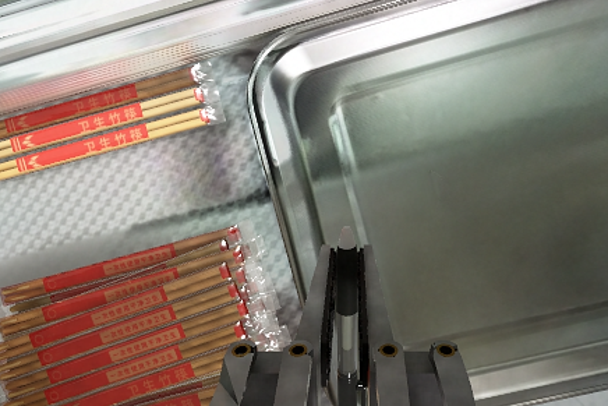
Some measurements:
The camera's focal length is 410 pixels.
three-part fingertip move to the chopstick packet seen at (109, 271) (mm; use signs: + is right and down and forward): (-180, 52, 83)
